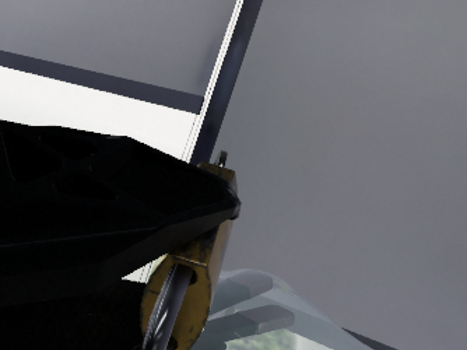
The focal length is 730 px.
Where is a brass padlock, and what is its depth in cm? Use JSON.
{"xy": [172, 279], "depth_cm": 10.8}
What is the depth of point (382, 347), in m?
0.957
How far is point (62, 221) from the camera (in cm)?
9.8
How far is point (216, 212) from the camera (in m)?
0.112
